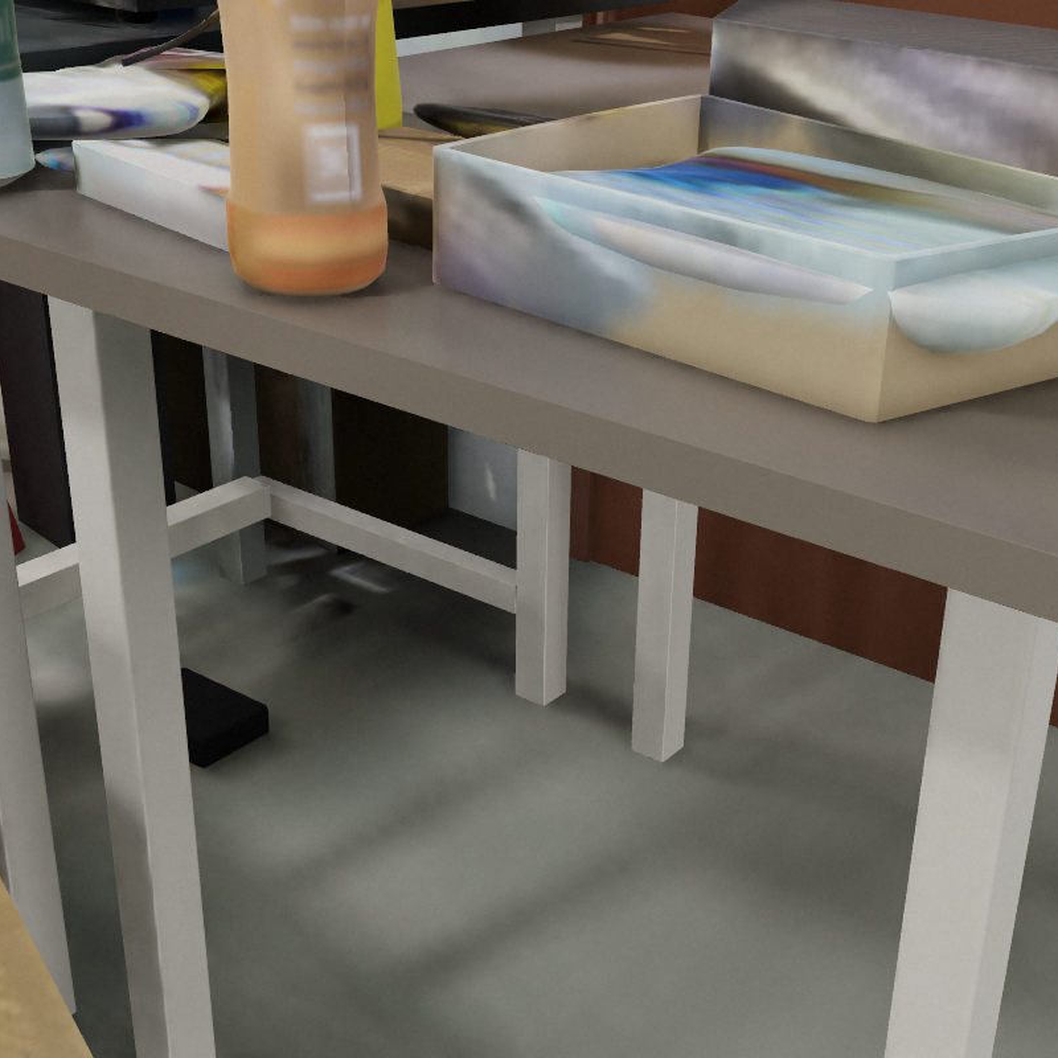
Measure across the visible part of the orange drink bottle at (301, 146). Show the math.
Actual size ≈ 5.8 cm
Edges: (230, 150), (378, 143)
Size in pixels = √((378 − 230)² + (150 − 143)²) = 148 px
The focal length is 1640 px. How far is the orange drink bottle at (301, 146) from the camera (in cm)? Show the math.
Depth = focal length × actual size / size in pixels = 1640 × 5.8 / 148 = 64.3 cm
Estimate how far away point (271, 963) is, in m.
1.35
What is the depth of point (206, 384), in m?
1.85
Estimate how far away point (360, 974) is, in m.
1.34
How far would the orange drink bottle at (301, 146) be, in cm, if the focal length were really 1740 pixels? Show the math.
Depth = focal length × actual size / size in pixels = 1740 × 5.8 / 148 = 68.2 cm
